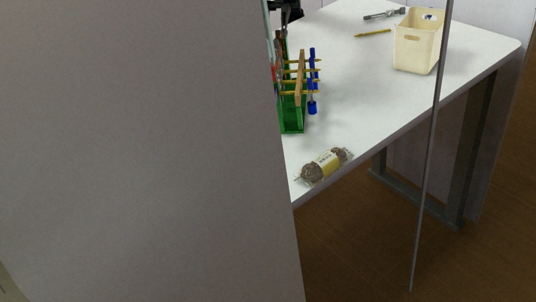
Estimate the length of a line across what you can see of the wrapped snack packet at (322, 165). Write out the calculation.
Actual size ≈ 4.4 cm
Edge pixels: (317, 157), (329, 176)
Size in the image = √((329 - 317)² + (176 - 157)²) = 22 px
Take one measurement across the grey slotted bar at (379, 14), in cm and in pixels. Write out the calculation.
Actual size ≈ 13.6 cm
Edge pixels: (363, 18), (405, 10)
Size in the image = √((405 - 363)² + (18 - 10)²) = 43 px
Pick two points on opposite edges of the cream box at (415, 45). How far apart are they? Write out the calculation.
Actual size ≈ 16.8 cm
Edge pixels: (412, 72), (421, 6)
Size in the image = √((421 - 412)² + (72 - 6)²) = 67 px
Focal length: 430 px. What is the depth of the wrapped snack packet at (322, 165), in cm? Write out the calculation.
Distance from the camera = focal length · actual size / size in the image = 430 · 4.4 / 22 = 86.0 cm
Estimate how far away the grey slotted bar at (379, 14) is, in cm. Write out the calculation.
Distance from the camera = focal length · actual size / size in the image = 430 · 13.6 / 43 = 136.0 cm
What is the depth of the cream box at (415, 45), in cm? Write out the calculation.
Distance from the camera = focal length · actual size / size in the image = 430 · 16.8 / 67 = 107.8 cm
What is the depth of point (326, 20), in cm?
137.5
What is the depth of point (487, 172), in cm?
144.4
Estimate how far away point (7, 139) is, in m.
0.44
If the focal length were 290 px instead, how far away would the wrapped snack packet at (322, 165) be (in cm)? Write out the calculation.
Distance from the camera = focal length · actual size / size in the image = 290 · 4.4 / 22 = 58.0 cm
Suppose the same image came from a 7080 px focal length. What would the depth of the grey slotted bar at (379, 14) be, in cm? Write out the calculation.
Distance from the camera = focal length · actual size / size in the image = 7080 · 13.6 / 43 = 2239.3 cm
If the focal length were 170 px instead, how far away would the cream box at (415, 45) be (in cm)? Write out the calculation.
Distance from the camera = focal length · actual size / size in the image = 170 · 16.8 / 67 = 42.6 cm
